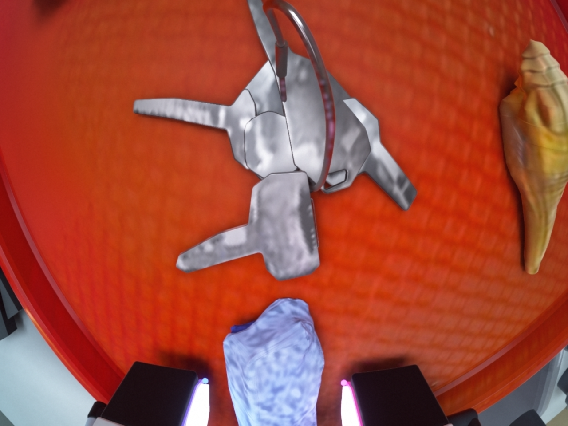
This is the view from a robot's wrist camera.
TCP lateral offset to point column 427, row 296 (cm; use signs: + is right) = +5.5
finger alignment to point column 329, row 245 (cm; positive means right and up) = (+1.7, +5.8)
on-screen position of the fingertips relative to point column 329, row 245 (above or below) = below
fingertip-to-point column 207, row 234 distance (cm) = 6.6
